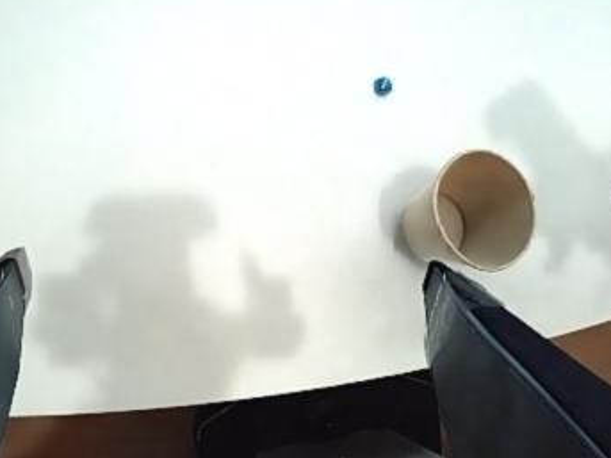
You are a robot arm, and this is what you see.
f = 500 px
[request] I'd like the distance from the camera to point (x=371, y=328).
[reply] about 37.1 cm
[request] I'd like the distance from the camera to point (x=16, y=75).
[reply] about 34.9 cm
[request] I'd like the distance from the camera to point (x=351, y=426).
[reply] about 96.3 cm
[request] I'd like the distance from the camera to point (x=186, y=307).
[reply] about 35.1 cm
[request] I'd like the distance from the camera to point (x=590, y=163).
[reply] about 42.6 cm
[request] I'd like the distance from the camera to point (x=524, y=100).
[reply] about 42.1 cm
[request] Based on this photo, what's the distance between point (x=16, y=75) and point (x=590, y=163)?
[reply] about 52.2 cm
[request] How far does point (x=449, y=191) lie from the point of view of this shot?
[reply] about 37.5 cm
